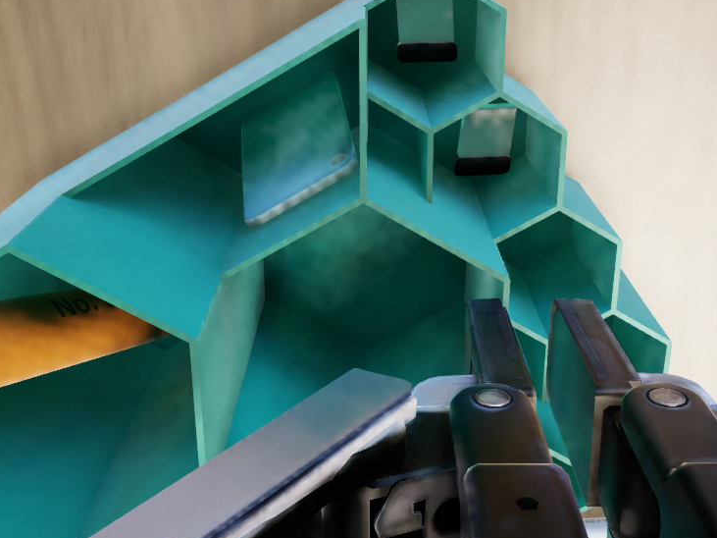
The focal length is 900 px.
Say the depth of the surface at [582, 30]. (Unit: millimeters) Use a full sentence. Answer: The surface at [582, 30] sits 203mm from the camera.
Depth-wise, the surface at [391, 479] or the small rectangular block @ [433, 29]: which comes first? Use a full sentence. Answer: Checking the surface at [391, 479] against the small rectangular block @ [433, 29], the one with less depth is the surface at [391, 479].
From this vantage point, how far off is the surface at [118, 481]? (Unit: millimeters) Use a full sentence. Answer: The surface at [118, 481] lies at roughly 175mm from the camera.
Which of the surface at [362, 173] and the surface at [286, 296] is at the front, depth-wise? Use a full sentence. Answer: When the surface at [362, 173] and the surface at [286, 296] are compared by distance to the camera, the closer is the surface at [362, 173].
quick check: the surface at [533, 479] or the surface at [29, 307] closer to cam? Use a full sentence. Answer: The surface at [533, 479] and the surface at [29, 307] differ in depth, and the closer of them is the surface at [533, 479].
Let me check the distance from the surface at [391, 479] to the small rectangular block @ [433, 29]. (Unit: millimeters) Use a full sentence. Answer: The surface at [391, 479] and the small rectangular block @ [433, 29] are 113mm apart.
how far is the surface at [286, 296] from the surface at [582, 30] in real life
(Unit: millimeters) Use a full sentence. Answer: The distance from the surface at [582, 30] to the surface at [286, 296] is 94mm.
